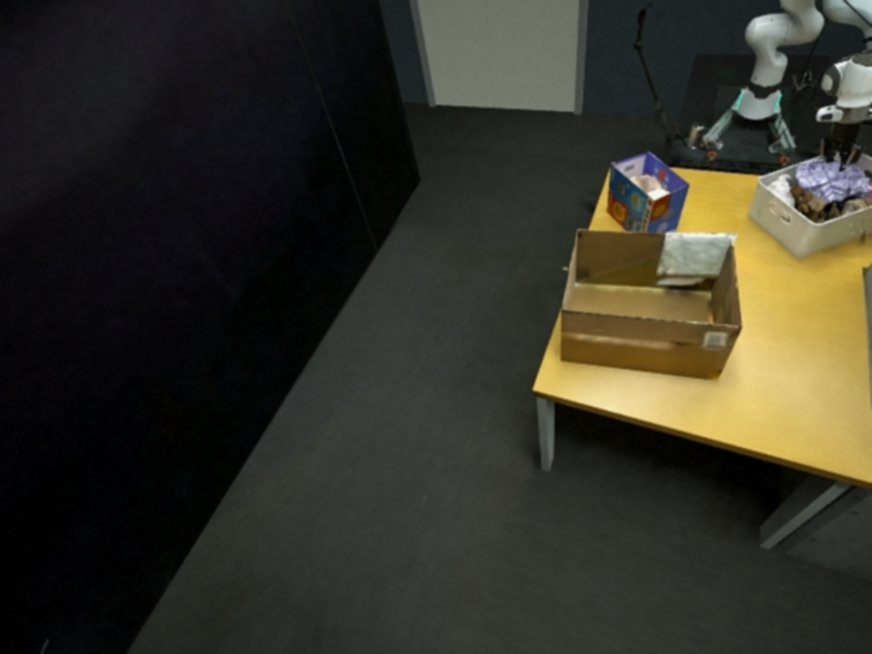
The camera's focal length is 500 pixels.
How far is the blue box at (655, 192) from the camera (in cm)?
184.4
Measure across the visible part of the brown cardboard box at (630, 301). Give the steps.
Actual size ≈ 51.4 cm
Edge pixels: (564, 296), (741, 311)
Size in pixels = √((741 − 564)² + (311 − 296)²) = 178 px
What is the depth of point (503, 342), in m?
2.648
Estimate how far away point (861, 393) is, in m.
1.425
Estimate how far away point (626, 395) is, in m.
1.545
